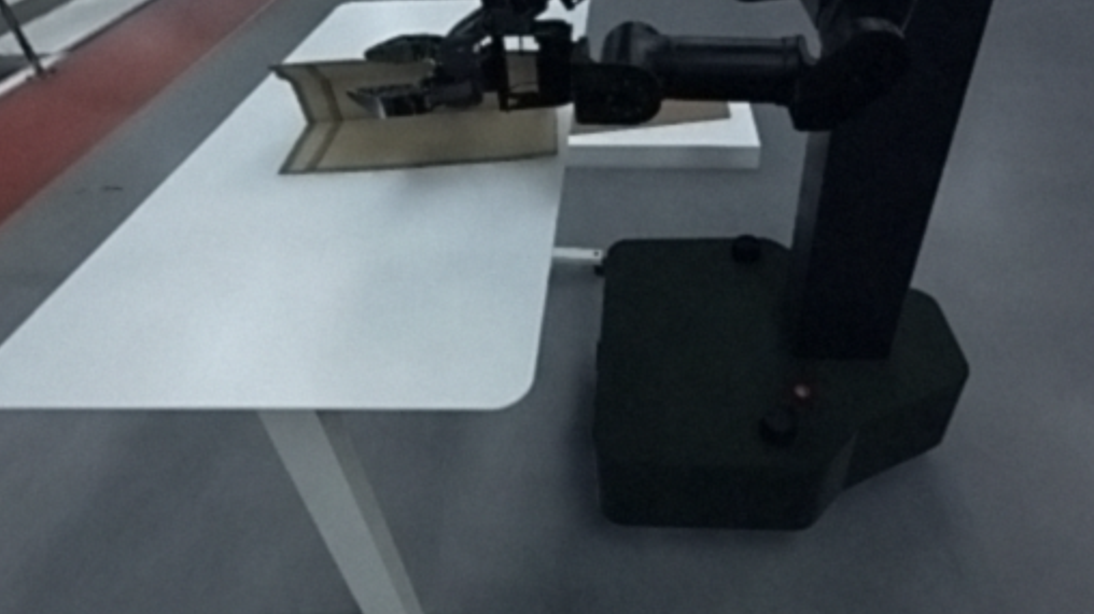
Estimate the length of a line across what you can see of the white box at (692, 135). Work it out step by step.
Actual size ≈ 62.1 cm
Edge pixels: (581, 135), (757, 135)
Size in the image = 757 - 581 = 176 px
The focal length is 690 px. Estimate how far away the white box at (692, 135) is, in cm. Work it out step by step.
Distance from the camera = focal length × actual size / size in the image = 690 × 62.1 / 176 = 243.5 cm
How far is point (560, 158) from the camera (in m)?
1.030
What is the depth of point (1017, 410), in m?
1.557
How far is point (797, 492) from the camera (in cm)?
116.5
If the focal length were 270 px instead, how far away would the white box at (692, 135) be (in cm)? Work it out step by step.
Distance from the camera = focal length × actual size / size in the image = 270 × 62.1 / 176 = 95.3 cm
